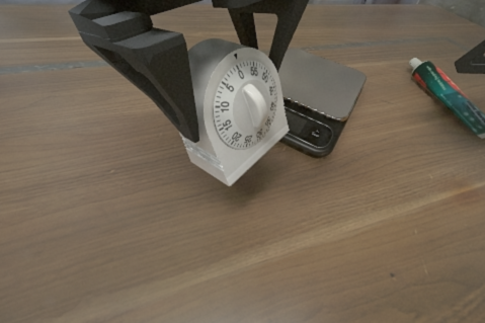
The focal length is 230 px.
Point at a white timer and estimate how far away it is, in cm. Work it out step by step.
Position in the image: (233, 94)
Endpoints: (227, 185), (243, 45)
Size in the image = √((243 − 227)² + (185 − 45)²) = 141 px
True size ≈ 9.6 cm
Depth = focal length × true size ÷ size in the image = 230 × 9.6 ÷ 141 = 15.7 cm
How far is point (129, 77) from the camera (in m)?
0.13
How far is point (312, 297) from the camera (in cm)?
19.0
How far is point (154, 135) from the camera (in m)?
0.29
